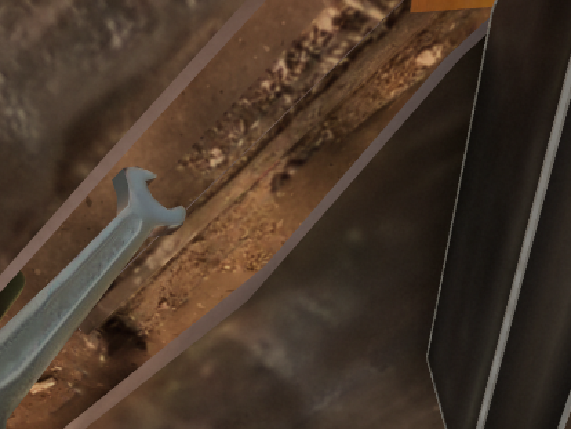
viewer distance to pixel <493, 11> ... 9.3 cm
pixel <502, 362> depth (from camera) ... 7.7 cm
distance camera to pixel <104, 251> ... 24.5 cm
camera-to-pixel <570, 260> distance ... 7.0 cm
